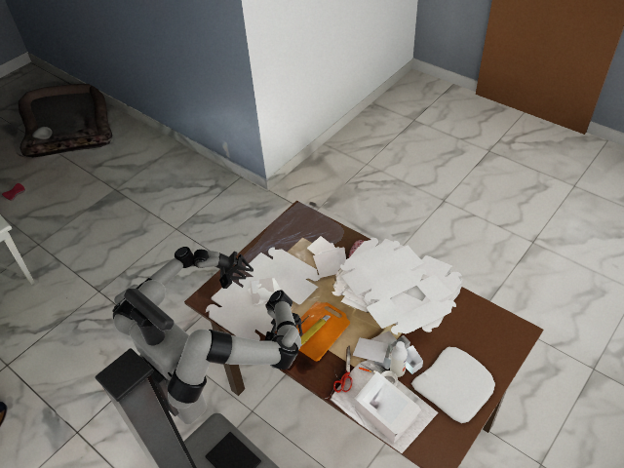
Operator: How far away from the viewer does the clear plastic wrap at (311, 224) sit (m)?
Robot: Its depth is about 2.69 m.
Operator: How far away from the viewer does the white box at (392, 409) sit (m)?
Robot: Its depth is about 1.98 m.
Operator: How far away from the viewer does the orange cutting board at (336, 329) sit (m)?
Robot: Its depth is about 2.31 m.
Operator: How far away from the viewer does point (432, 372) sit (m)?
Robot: Its depth is about 2.15 m.
